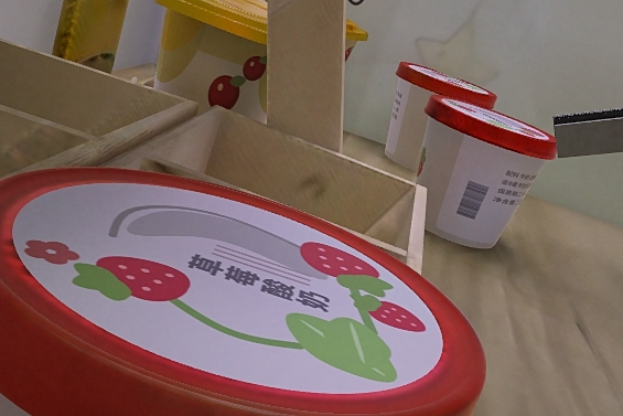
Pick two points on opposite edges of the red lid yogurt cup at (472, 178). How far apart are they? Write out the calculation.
Actual span ≈ 7.7 cm
Edges: (449, 240), (486, 142)
Apparent span = √((486 - 449)² + (240 - 142)²) = 105 px
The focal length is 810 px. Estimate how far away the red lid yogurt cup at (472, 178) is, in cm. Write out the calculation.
Distance = focal length × actual span / apparent span = 810 × 7.7 / 105 = 59.4 cm
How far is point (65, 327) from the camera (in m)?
0.115
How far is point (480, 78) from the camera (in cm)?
82.9
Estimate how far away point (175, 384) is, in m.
0.108
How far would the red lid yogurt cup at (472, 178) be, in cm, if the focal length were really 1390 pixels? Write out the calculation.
Distance = focal length × actual span / apparent span = 1390 × 7.7 / 105 = 101.9 cm
